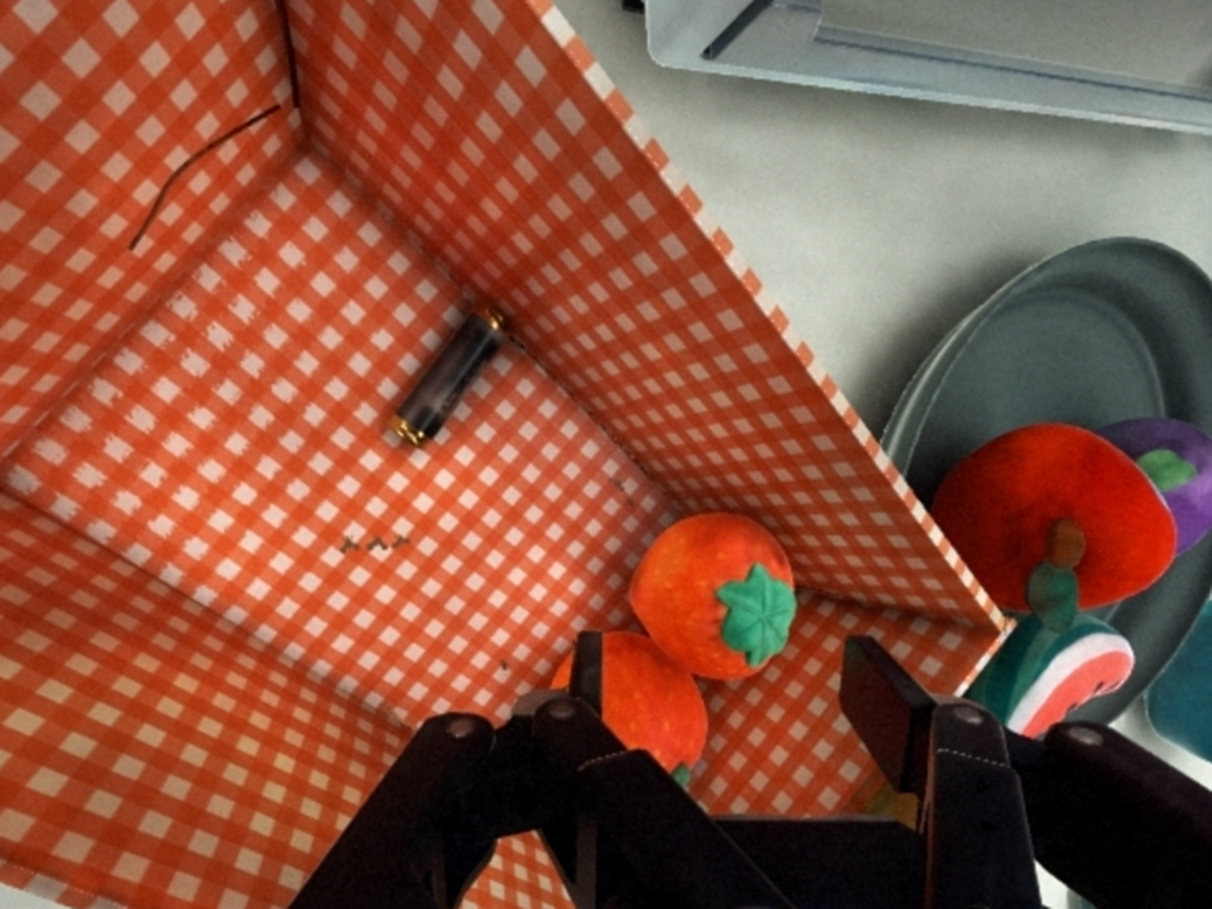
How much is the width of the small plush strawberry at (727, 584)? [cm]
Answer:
5.6
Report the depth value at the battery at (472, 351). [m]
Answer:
0.191
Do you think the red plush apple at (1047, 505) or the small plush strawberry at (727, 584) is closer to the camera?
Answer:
small plush strawberry
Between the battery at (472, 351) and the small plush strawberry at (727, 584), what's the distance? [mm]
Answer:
107
